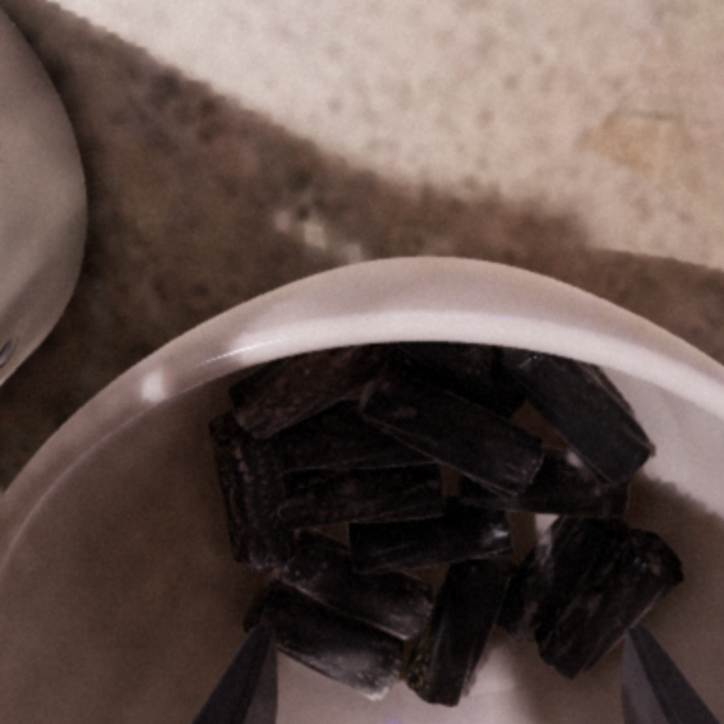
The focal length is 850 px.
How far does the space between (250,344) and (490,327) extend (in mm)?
31

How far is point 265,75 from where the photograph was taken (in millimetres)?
174

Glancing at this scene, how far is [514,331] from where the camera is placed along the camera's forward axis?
0.357 ft

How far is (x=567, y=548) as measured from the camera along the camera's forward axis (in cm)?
20.1

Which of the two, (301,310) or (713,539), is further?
(713,539)

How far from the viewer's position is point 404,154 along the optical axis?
179 millimetres

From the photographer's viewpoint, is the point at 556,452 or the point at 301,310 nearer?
the point at 301,310

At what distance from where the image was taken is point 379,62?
0.559 ft

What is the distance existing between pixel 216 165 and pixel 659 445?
11.6 cm

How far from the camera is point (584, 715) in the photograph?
0.681 ft

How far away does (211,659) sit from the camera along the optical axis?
208 millimetres

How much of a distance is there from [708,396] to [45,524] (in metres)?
0.109

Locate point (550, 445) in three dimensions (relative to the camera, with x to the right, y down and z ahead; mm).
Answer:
(45, 20, 203)

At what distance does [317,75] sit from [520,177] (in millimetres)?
48

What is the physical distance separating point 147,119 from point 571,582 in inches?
5.60

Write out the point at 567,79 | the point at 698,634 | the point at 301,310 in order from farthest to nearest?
the point at 698,634, the point at 567,79, the point at 301,310

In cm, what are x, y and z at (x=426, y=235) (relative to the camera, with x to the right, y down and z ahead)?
(1.5, -2.8, 18.7)

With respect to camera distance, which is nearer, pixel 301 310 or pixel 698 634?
pixel 301 310

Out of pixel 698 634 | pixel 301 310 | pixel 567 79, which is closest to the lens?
pixel 301 310

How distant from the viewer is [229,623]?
215 mm

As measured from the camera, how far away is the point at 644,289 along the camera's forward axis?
0.621 feet

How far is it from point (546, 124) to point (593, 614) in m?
0.110

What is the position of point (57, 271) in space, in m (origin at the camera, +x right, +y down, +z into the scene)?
(-0.063, -0.019, 0.180)
